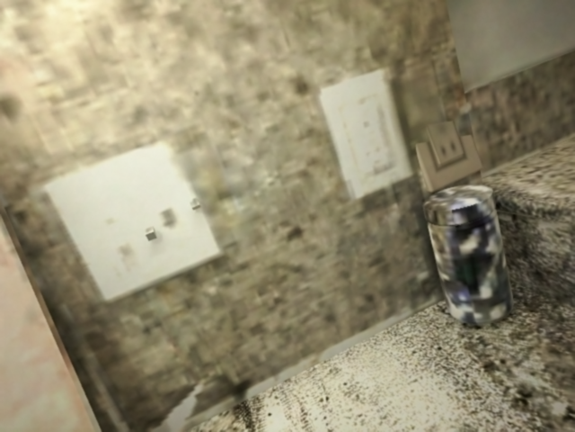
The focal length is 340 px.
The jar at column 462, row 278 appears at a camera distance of 34.1 cm.
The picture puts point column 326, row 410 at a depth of 31.5 cm.
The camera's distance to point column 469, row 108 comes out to 39.0 cm.
